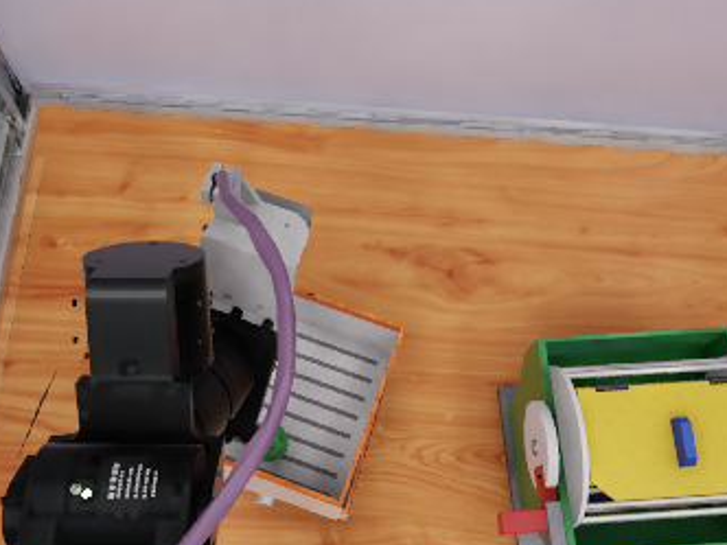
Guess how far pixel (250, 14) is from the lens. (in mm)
Approx. 773 millimetres
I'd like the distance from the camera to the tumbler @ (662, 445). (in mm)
Approx. 601 millimetres
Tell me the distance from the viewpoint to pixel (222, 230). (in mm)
Approx. 476 millimetres
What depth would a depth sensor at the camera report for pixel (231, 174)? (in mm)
Approx. 465 millimetres
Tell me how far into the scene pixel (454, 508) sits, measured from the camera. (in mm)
Approx. 758 millimetres
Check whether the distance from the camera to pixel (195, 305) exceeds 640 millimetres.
No
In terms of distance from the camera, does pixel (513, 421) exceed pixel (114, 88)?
No
